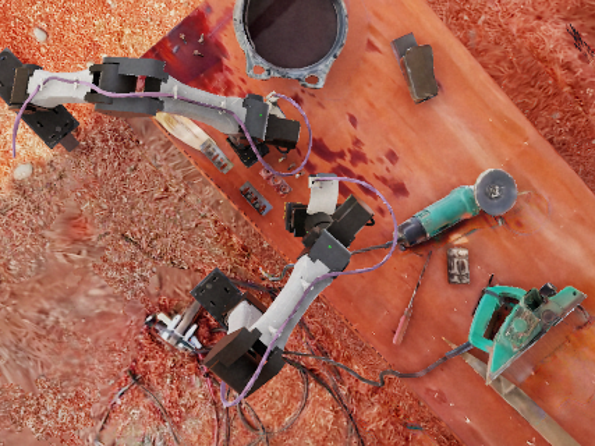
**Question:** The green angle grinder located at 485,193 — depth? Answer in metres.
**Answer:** Depth: 1.70 meters.

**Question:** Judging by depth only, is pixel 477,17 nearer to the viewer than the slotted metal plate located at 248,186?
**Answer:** no

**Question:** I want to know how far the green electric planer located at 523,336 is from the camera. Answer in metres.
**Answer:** It's 1.64 meters away.

